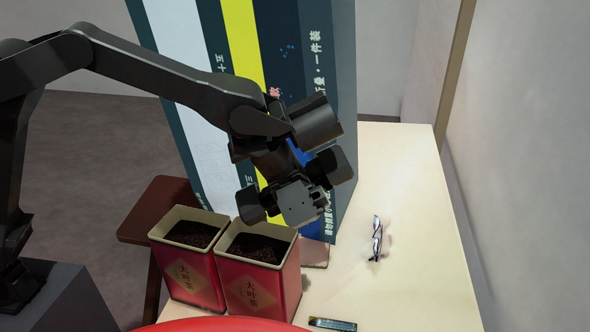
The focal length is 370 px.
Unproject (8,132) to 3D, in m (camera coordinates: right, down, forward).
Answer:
(-0.319, -0.037, 0.410)

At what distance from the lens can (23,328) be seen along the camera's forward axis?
521 millimetres

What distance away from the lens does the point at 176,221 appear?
28.52 inches

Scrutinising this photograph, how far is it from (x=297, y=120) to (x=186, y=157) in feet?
1.416

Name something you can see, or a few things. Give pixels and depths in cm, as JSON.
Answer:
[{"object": "blue lighter", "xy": [322, 322], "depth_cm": 67.7}, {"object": "eyeglasses", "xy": [377, 221], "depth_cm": 87.8}]

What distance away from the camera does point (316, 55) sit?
56.5cm

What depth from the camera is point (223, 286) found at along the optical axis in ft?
2.158

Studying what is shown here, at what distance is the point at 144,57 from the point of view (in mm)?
396

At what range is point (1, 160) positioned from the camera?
1.398ft

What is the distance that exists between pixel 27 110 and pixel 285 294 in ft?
1.477

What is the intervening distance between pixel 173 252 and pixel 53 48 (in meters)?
0.390

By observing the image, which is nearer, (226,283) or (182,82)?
(182,82)

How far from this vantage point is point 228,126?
0.438m

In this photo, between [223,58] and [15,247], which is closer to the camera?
[15,247]

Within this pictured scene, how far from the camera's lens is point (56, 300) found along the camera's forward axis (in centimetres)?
56.1

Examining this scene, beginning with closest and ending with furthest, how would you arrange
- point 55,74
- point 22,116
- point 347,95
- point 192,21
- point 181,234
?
point 55,74 → point 22,116 → point 192,21 → point 181,234 → point 347,95

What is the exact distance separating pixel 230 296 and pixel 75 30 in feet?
1.611

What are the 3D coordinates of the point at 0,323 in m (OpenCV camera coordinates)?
(-0.424, 0.227, 0.529)
